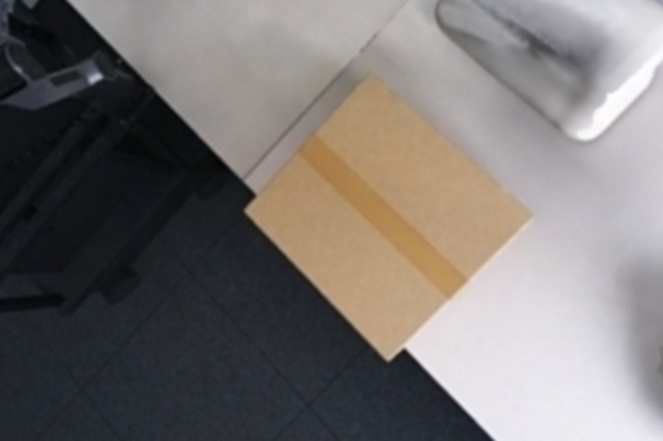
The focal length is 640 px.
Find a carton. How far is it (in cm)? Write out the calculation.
Pixel: (391, 240)
Opposite edges: (310, 137), (462, 290)
Apparent size = √((462 - 310)² + (290 - 137)²) = 216 px
Actual size ≈ 35.9 cm
Depth = focal length · actual size / apparent size = 640 · 35.9 / 216 = 106.4 cm
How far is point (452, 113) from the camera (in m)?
1.237
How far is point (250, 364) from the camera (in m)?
2.111
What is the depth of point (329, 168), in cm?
109.6
